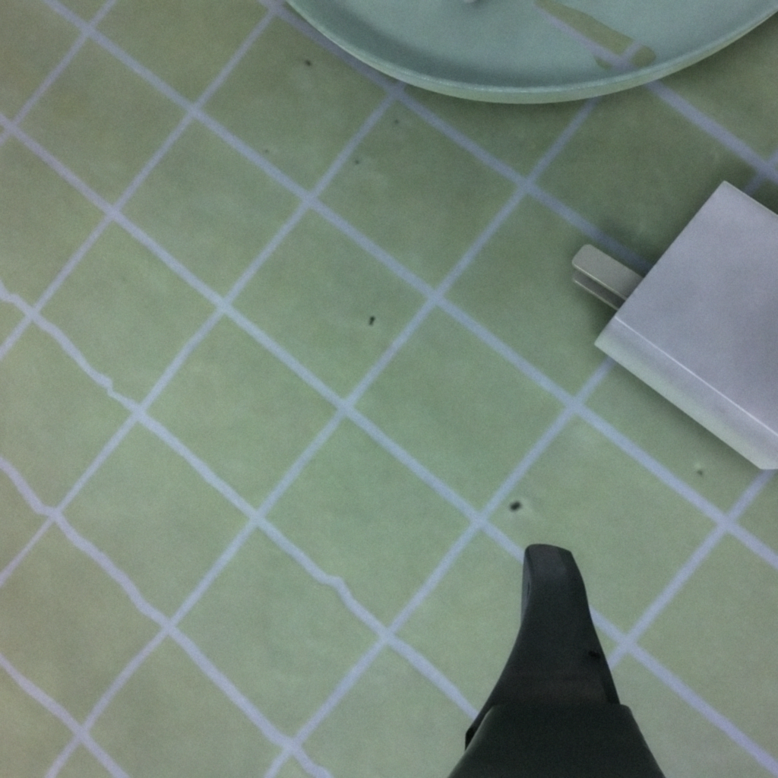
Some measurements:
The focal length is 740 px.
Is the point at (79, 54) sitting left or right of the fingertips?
Pretty sure it's left.
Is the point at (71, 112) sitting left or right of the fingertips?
Pretty sure it's left.
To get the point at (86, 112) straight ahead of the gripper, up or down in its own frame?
Move the gripper up.
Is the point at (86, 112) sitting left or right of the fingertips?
Pretty sure it's left.
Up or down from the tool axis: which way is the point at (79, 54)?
The gripper should go up.
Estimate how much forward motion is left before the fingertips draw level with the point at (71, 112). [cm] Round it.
That'd be 14 centimetres.
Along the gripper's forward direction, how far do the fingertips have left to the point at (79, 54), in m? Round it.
The point at (79, 54): 0.15 metres.
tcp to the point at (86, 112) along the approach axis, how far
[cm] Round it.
About 14 centimetres along the axis.
